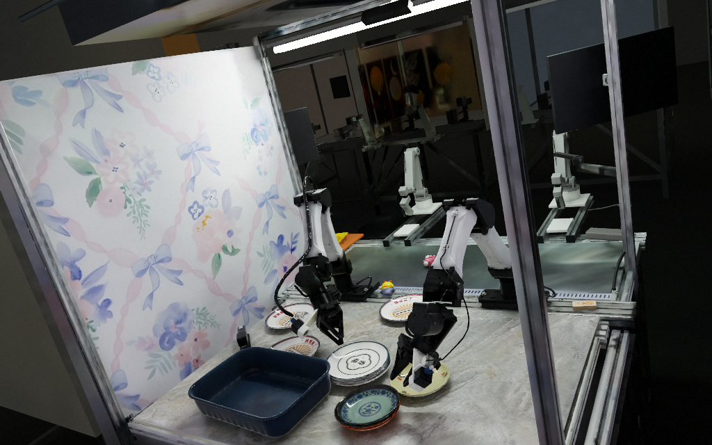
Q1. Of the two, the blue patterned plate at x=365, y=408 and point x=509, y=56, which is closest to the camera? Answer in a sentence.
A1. Looking at the blue patterned plate at x=365, y=408 and point x=509, y=56, the camera sits closer to point x=509, y=56.

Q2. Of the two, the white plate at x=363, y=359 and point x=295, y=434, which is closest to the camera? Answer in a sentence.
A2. Looking at the white plate at x=363, y=359 and point x=295, y=434, the camera sits closer to point x=295, y=434.

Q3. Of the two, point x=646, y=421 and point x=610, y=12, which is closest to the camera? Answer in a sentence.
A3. Looking at point x=646, y=421 and point x=610, y=12, the camera sits closer to point x=610, y=12.

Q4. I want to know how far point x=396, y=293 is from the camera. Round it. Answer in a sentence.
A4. Along the camera's viewing axis, point x=396, y=293 is 187 centimeters out.

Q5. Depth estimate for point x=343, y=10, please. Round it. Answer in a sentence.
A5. Relative to the camera, point x=343, y=10 sits at a depth of 181 centimeters.

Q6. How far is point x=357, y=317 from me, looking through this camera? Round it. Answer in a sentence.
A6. The distance between the lens and point x=357, y=317 is 177 centimeters.

